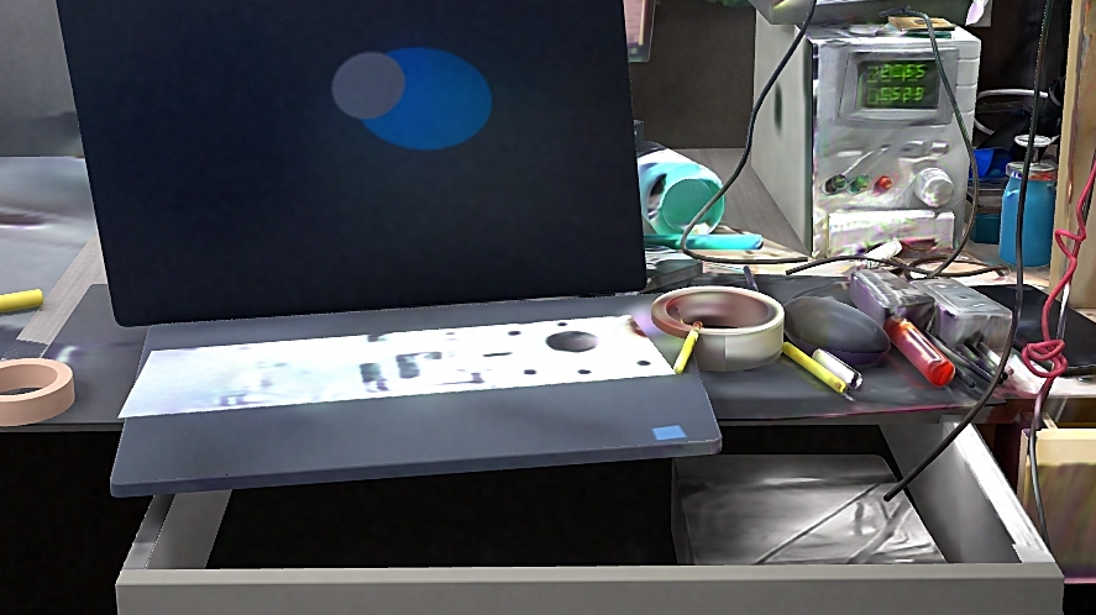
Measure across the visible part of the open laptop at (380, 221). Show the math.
Physical span ≈ 40.2 cm
Endpoints: (100, 242), (641, 202)
Apparent span = √((641 - 100)² + (242 - 202)²) = 542 px
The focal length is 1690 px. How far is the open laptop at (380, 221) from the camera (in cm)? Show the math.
Depth = focal length × physical span / apparent span = 1690 × 40.2 / 542 = 125.3 cm
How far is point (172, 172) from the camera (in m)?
1.244
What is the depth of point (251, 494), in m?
1.252
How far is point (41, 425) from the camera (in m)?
1.128
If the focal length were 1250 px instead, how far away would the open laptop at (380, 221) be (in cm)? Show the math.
Depth = focal length × physical span / apparent span = 1250 × 40.2 / 542 = 92.7 cm
